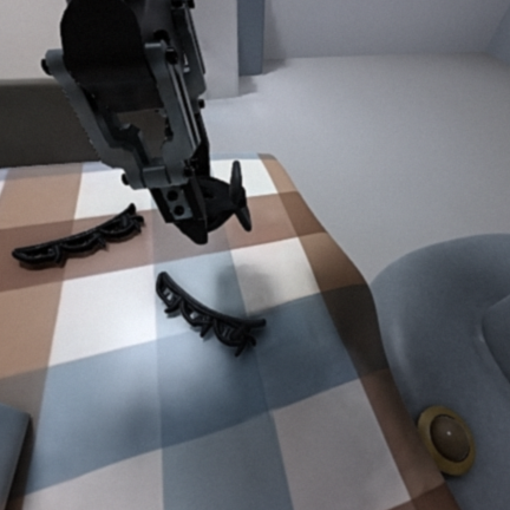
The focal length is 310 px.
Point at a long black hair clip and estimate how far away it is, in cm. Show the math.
Pixel: (183, 299)
Endpoints: (157, 293), (256, 340)
Apparent size = sqrt((256 - 157)^2 + (340 - 293)^2) = 110 px
Actual size: about 8.3 cm
Distance from the camera = focal length * actual size / apparent size = 310 * 8.3 / 110 = 23.4 cm
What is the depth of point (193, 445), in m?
0.18
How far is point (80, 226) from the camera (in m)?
0.27
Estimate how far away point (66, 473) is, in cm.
16.5
